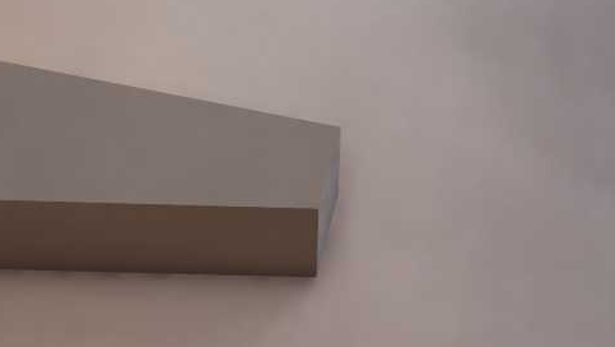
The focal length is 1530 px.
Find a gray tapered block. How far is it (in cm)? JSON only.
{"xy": [218, 203], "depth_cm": 58.1}
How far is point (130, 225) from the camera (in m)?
0.58
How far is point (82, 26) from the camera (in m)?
0.72
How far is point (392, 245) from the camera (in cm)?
62.0
